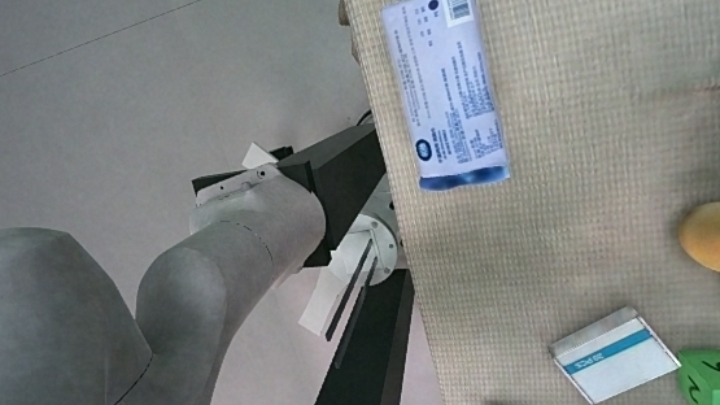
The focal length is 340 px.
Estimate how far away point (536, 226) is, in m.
0.479
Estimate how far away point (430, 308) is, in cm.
54.3
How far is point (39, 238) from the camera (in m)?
0.213
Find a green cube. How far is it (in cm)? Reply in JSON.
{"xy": [708, 386], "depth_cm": 42.1}
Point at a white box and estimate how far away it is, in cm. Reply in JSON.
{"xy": [589, 360], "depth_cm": 48.1}
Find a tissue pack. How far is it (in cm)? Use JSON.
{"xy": [467, 108], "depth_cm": 35.8}
